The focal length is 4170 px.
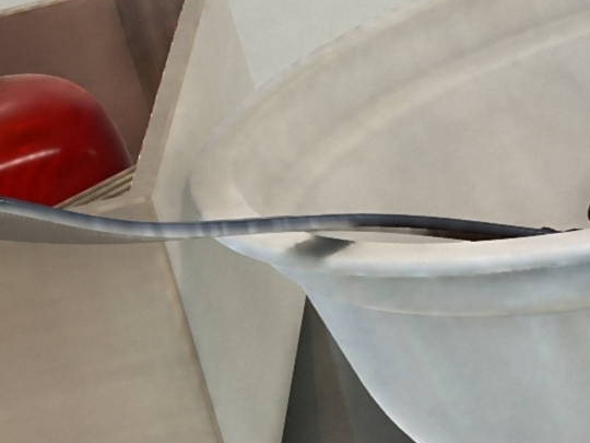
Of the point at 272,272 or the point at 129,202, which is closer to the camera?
the point at 129,202

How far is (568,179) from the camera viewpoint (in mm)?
682

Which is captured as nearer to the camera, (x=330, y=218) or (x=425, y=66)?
(x=330, y=218)

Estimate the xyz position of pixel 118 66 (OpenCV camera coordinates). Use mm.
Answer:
(-31, -27, 724)

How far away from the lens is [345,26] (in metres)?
0.882

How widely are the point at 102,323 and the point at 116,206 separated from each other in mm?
18

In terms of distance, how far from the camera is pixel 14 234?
54.1cm

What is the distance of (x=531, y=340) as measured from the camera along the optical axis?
572 millimetres

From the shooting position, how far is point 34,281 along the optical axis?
605 mm

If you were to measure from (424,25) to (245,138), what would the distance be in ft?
0.172

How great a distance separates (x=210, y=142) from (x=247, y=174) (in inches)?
0.39

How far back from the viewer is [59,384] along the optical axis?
24.00 inches

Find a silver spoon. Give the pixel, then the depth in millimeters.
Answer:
(60, 222), 526 millimeters

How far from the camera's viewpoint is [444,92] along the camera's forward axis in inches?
26.56

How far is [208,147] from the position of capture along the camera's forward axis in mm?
635

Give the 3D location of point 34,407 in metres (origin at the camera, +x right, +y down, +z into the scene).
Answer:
(-0.038, 0.027, 0.611)

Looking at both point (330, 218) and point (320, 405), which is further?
point (320, 405)

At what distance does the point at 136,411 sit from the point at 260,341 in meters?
0.060
